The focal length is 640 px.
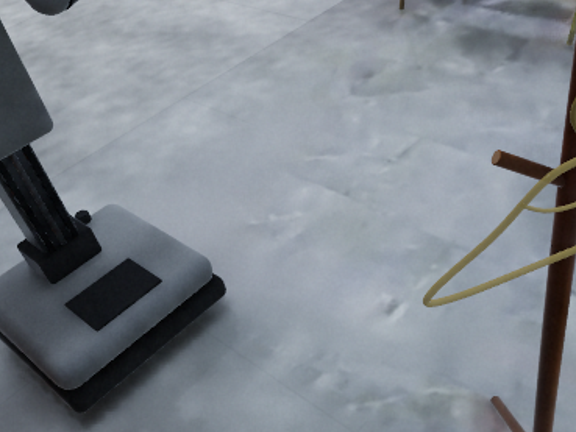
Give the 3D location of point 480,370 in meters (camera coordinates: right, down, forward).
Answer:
(0.455, 0.366, 1.459)

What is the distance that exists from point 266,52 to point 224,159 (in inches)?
32.77

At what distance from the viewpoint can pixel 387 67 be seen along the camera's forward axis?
265.5 cm

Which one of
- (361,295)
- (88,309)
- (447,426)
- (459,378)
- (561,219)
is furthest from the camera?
(361,295)

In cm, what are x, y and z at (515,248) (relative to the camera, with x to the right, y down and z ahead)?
(64.0, 9.1, 173.5)

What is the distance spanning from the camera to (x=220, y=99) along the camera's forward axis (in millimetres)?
2705

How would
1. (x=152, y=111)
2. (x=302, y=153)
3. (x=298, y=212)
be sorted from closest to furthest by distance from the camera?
(x=298, y=212)
(x=302, y=153)
(x=152, y=111)

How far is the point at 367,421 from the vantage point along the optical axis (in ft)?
4.65

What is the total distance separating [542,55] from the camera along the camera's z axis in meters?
2.51

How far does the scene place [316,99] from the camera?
8.417 ft

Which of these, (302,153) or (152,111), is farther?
(152,111)

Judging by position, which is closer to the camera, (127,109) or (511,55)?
(511,55)

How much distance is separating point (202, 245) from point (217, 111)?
0.81m

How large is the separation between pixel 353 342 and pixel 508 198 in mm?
698

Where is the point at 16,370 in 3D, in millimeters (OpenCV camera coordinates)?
(-725, 416, 1755)

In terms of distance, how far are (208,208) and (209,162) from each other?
0.27 meters

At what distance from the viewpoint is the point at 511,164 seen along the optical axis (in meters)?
0.68

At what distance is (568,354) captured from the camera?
1442mm

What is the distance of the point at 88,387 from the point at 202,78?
1.68 meters

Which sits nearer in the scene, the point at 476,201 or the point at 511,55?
the point at 476,201

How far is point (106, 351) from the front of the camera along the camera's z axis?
1.53 meters

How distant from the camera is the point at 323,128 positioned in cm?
238.9

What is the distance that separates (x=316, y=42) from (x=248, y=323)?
1.66 m
